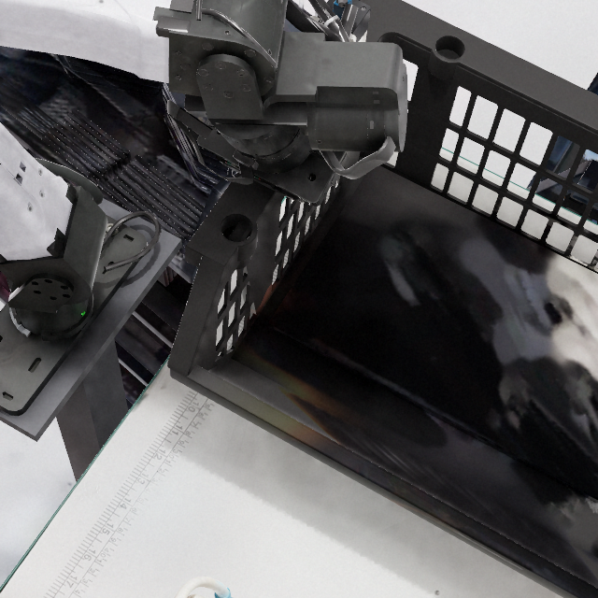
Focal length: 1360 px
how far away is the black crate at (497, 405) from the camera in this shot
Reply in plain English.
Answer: 1.126 m or so.
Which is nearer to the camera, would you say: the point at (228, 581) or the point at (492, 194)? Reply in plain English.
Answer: the point at (228, 581)
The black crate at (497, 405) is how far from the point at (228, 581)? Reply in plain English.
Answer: Approximately 0.262 m.
